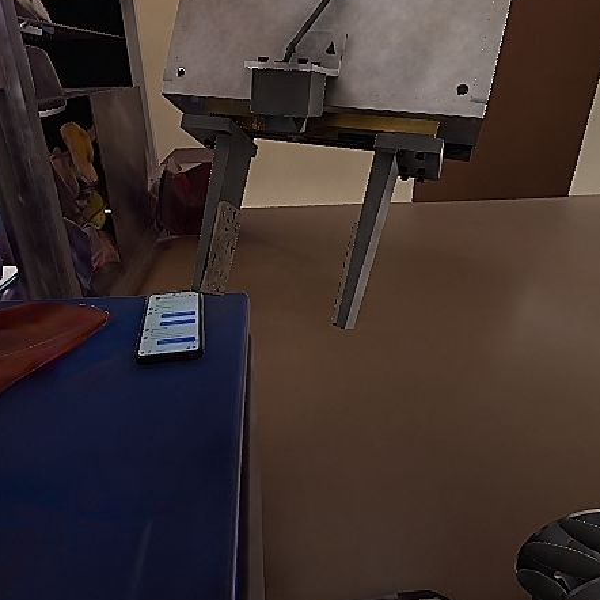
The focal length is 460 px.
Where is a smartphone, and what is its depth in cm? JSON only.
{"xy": [164, 316], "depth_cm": 60.3}
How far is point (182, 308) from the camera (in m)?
0.621
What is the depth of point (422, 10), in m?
0.184
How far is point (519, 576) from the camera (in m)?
0.594
